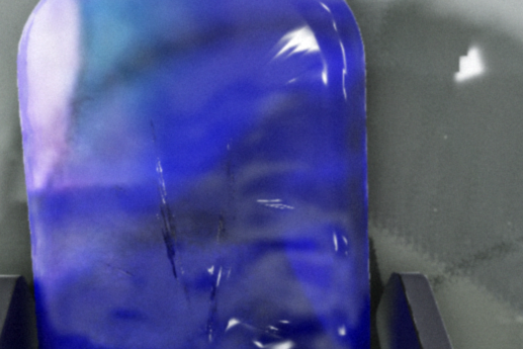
Q: How far must I translate sideways so my jaws align with pixel 31,27? Measure in centimeters. Round it.
A: 3 centimetres to the left
Q: In which direction and by how much should the end effector translate sideways to align with pixel 496,158? Measure in centimeters. Round it.
A: 7 centimetres to the right
Q: Tell me the distance between the camera and the dark blue container at 246,57. Measure in centimeters. Round it.
A: approx. 10 centimetres
Q: Along the direction of approach, how far does pixel 496,158 lie ahead of the tips? Measure in centimeters. Round it.
A: approx. 2 centimetres
